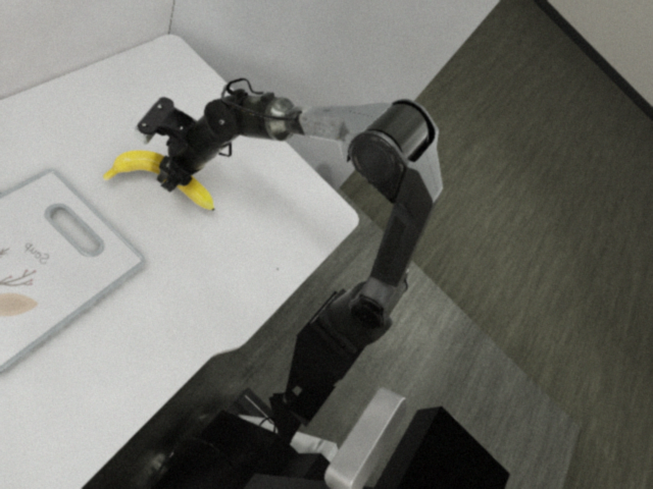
Tell me by how much the point at (240,257) is farther from the camera than the point at (257,93).
Around 0.224 metres.
Tell me by how much the point at (210,267) is farther from the camera than the point at (30,406).
Around 0.186 metres.
Give an estimate of the distance between the yellow banana at (119,164) and the point at (60,414).
Around 0.394 metres.
What's the 3D distance the white cutting board at (55,269) to the point at (30,406)?
Around 0.196 metres.
